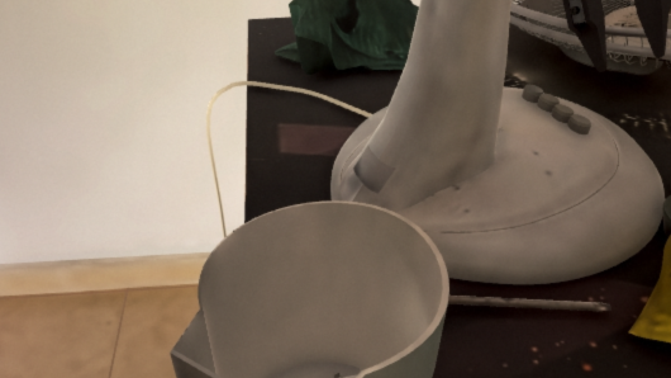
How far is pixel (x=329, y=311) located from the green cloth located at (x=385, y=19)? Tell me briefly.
40.1cm or so.
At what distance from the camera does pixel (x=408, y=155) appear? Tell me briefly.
43.9cm or so.
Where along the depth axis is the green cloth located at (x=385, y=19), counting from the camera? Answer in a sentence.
Its depth is about 67.9cm.
